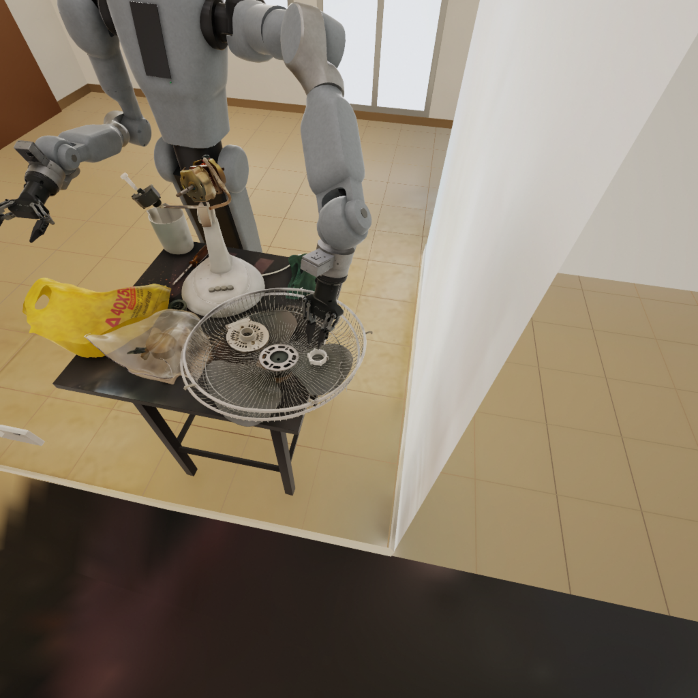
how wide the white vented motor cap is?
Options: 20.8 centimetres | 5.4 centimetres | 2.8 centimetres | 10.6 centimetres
10.6 centimetres
